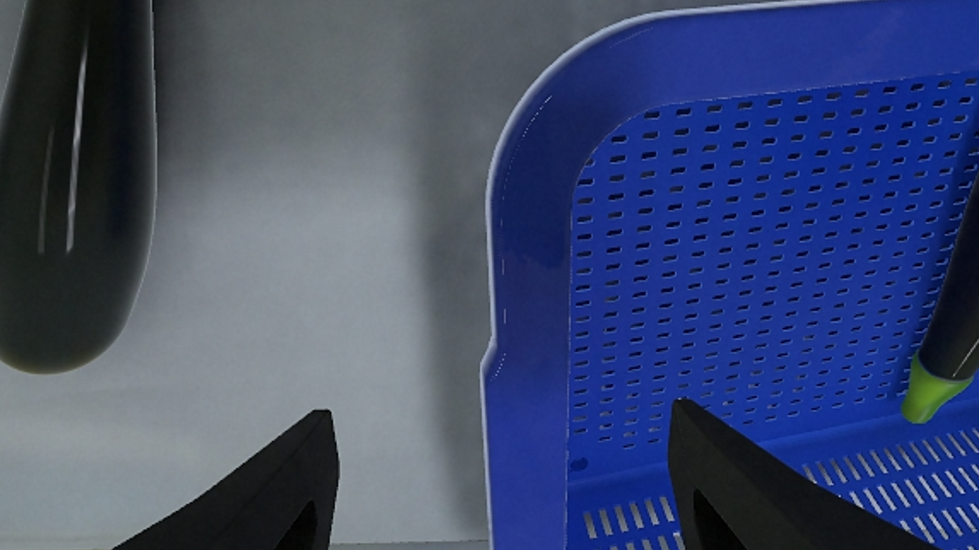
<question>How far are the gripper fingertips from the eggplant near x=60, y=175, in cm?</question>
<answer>13.9 cm.</answer>
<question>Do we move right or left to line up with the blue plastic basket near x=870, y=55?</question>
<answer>Right.</answer>
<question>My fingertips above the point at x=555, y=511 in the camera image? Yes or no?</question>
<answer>Yes.</answer>
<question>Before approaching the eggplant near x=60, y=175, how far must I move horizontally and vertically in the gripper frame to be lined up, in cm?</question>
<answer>11.5 cm to the left; 2.1 cm up.</answer>
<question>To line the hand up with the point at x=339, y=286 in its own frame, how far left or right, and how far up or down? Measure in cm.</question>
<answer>6.0 cm to the left; 4.4 cm down.</answer>
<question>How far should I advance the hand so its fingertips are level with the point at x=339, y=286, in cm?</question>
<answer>13.0 cm.</answer>
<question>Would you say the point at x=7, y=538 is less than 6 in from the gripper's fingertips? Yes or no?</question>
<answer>No.</answer>
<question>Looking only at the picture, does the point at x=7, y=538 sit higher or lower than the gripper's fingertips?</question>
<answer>Lower.</answer>
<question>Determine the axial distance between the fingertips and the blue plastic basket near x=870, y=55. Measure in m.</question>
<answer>0.041 m.</answer>
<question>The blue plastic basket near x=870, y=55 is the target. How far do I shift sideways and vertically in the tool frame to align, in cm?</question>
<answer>7.3 cm to the right; 5.7 cm up.</answer>
